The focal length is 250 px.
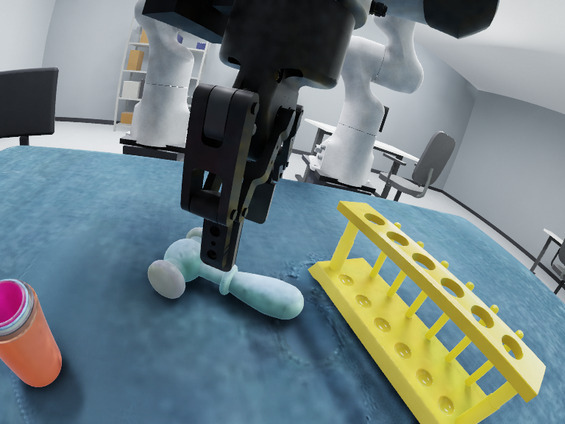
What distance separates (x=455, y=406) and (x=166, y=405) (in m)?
0.208

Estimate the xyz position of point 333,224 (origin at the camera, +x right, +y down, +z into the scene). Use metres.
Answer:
(0.082, 0.021, 0.400)

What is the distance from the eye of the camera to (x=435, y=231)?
0.524 m

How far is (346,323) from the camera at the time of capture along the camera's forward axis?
21.3 centimetres

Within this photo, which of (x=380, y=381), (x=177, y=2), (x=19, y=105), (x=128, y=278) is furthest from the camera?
(x=19, y=105)

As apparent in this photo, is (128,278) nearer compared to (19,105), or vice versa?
(128,278)

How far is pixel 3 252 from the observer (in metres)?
0.138

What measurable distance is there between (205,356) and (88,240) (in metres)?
0.174

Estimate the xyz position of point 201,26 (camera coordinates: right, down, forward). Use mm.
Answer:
(-51, -117, 125)

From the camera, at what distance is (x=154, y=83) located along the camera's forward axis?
459 millimetres

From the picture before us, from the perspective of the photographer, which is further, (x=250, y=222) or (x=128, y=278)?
(x=250, y=222)

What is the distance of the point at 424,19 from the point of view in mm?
147

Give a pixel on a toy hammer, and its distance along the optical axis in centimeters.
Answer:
(186, 258), 19.3 centimeters

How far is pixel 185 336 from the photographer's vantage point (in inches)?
6.28

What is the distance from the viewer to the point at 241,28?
4.04 inches

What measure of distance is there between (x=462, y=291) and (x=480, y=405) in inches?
3.48

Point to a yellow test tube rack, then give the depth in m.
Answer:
(358, 288), 0.241 m

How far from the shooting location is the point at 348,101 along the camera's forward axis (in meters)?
0.583

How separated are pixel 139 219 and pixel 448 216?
0.833 meters
